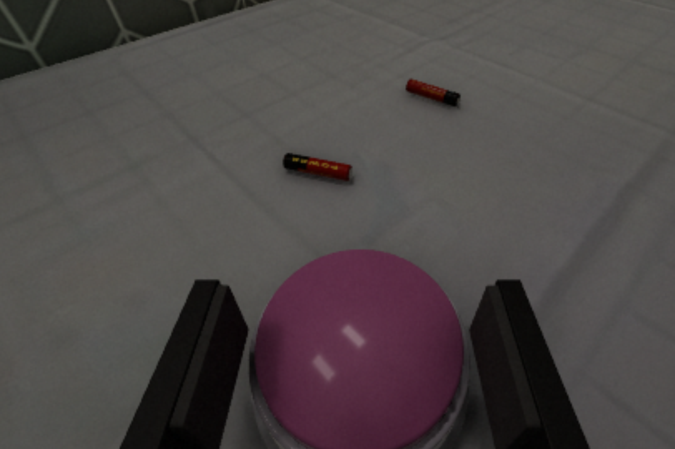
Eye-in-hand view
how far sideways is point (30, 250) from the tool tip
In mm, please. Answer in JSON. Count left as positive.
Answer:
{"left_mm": 174}
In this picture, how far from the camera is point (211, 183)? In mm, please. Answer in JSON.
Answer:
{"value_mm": 226}
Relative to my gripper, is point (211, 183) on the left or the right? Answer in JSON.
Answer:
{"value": "left"}
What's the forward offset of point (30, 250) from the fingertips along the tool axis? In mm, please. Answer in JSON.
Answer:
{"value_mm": 63}
